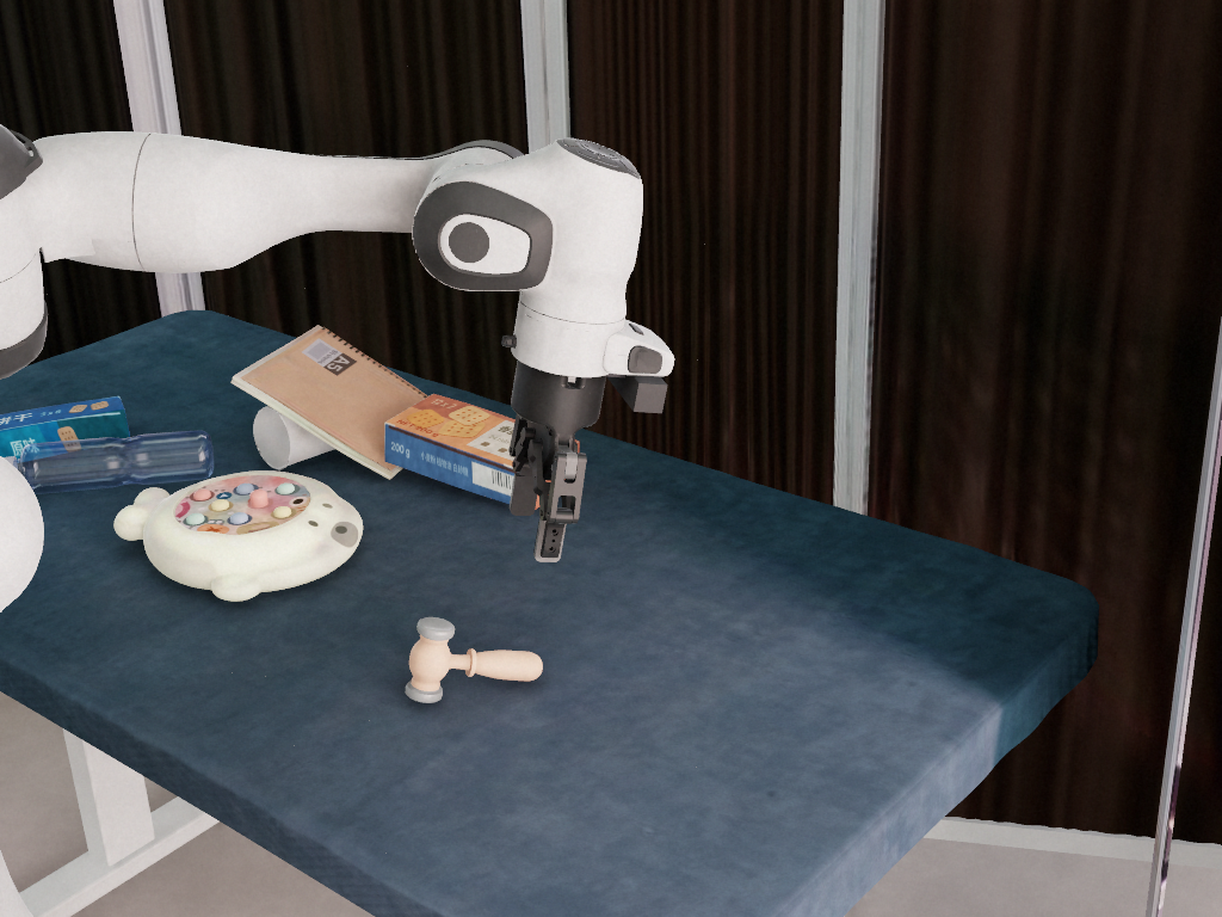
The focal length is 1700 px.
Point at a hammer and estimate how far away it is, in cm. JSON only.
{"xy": [431, 659], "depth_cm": 146.4}
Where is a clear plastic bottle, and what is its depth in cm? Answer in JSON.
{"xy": [106, 468], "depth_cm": 187.5}
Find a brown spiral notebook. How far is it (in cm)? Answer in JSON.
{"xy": [328, 394], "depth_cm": 194.3}
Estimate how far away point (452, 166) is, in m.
1.369
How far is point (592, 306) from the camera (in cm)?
134.6
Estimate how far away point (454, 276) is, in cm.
132.8
